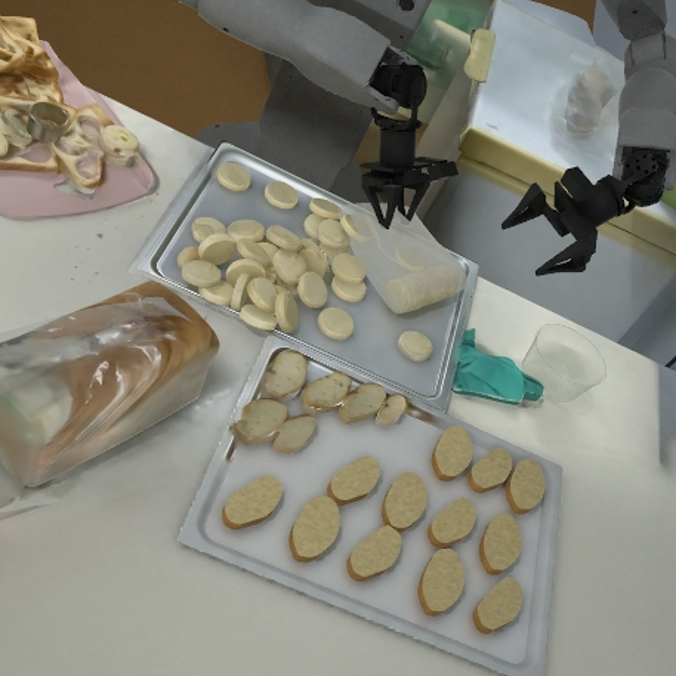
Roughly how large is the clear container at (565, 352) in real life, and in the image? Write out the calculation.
True size ≈ 12.0 cm
Edges: (535, 331), (586, 390)
Size in pixels = √((586 - 535)² + (390 - 331)²) = 78 px
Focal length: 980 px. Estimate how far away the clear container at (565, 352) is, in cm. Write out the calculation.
Depth = focal length · true size / size in pixels = 980 · 12.0 / 78 = 150.8 cm
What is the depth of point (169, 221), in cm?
140.1
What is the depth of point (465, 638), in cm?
117.5
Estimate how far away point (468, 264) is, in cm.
163.8
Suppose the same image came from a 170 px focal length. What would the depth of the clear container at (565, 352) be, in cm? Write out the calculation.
Depth = focal length · true size / size in pixels = 170 · 12.0 / 78 = 26.2 cm
